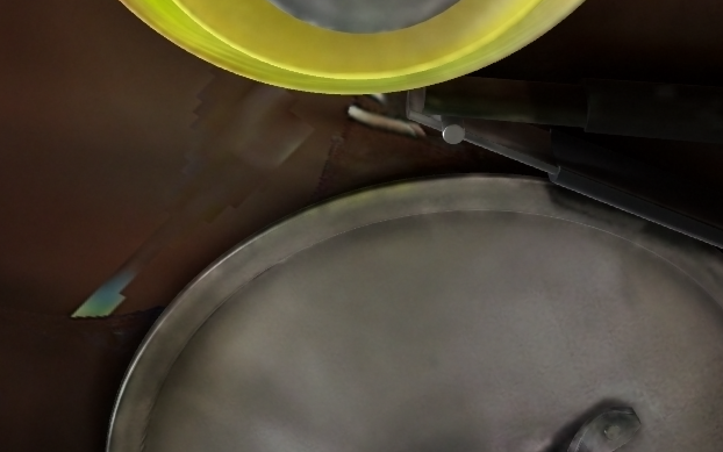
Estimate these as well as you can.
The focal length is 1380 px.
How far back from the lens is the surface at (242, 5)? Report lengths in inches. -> 9.1 in
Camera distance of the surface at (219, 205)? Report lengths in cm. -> 34.0 cm
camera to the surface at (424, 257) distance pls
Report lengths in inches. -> 13.5 in
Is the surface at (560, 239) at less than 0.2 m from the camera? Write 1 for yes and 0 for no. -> 0
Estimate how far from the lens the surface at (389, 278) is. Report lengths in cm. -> 34.6 cm
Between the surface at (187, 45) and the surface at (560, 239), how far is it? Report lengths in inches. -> 4.7 in
